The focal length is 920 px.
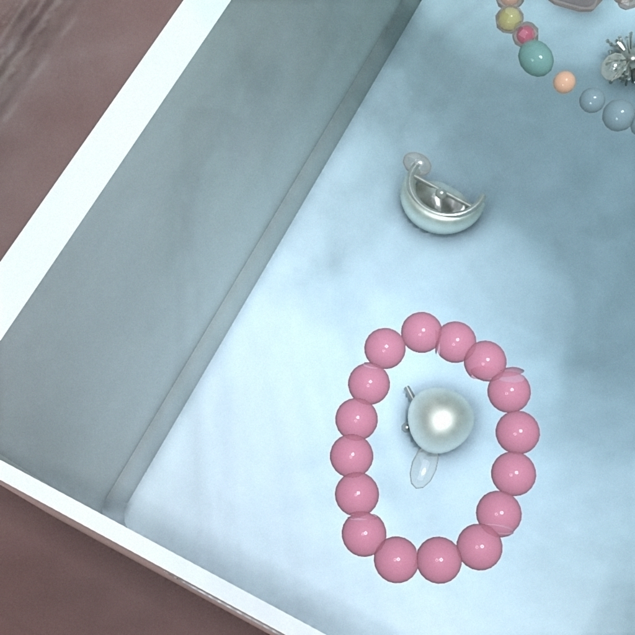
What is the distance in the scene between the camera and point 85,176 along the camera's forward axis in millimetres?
202

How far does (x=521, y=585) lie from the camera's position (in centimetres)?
24.9

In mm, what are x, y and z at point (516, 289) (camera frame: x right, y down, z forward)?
(61, -8, 284)

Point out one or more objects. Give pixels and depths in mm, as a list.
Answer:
- silver jewellery (624, 62): 305 mm
- colourful charm bracelet (528, 55): 307 mm
- silver crescent earring (433, 212): 287 mm
- large pearl jewellery (443, 419): 256 mm
- pink bead bracelet (477, 363): 263 mm

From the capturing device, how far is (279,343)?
283 mm

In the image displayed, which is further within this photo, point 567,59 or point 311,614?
point 567,59

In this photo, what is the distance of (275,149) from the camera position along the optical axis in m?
0.276

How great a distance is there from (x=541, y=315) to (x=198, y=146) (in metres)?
0.117

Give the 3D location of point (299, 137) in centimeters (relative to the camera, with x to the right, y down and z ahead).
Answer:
(-0.6, -5.6, 28.9)

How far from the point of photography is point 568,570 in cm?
25.0

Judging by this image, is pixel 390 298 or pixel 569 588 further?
pixel 390 298

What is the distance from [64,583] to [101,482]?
30mm

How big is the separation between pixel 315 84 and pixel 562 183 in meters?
0.086

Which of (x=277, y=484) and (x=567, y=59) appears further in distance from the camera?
(x=567, y=59)

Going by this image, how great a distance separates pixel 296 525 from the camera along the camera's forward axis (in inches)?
10.26

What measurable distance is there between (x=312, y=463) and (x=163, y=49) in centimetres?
12.2

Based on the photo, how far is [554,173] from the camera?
29.9 cm

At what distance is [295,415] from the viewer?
0.273m
